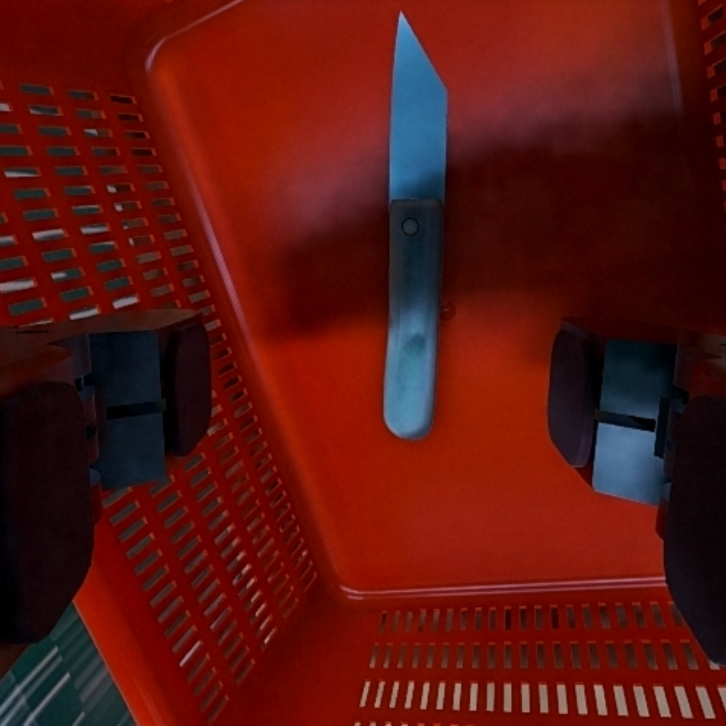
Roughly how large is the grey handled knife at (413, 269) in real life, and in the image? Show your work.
Real size ≈ 15.0 cm
Opposite edges: (408, 439), (421, 45)
Size in pixels = √((421 − 408)² + (439 − 45)²) = 394 px
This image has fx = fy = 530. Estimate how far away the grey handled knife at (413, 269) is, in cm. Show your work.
Distance = focal length × real size ÷ size in pixels = 530 × 15.0 ÷ 394 = 20.2 cm
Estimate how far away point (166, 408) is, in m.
0.12
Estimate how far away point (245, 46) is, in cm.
20.6
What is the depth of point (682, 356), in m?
0.09
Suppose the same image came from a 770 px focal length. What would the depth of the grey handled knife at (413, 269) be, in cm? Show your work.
Distance = focal length × real size ÷ size in pixels = 770 × 15.0 ÷ 394 = 29.3 cm
